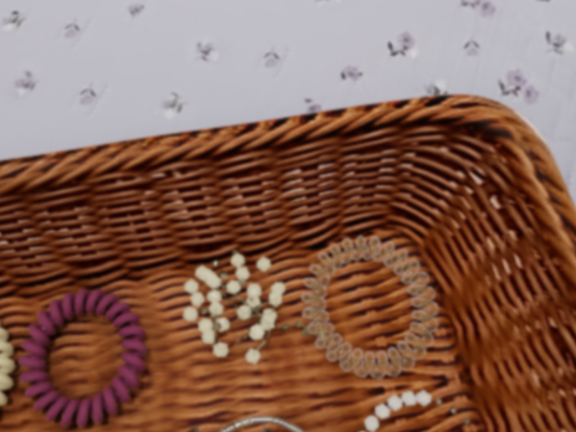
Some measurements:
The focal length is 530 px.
- I'm checking: the cream coil hair tie at (2, 400) further than 120 mm from the camera?
- yes
- For this image, determine the depth of pixel (78, 266). Reply in plain English.
- Looking through the camera, pixel (78, 266) is about 216 mm away.
- Please report the distance between the lens and the purple coil hair tie at (103, 300). Reply in plain English.
- In camera coordinates, the purple coil hair tie at (103, 300) has a depth of 209 mm.
- What's the distance from my viewpoint to pixel (556, 412)? Reply in plain English.
- From the viewpoint of this photo, pixel (556, 412) is 191 mm away.
- Depth estimate for the clear coil hair tie at (412, 265), please. Reply in plain English.
- The clear coil hair tie at (412, 265) appears at a camera distance of 226 mm.
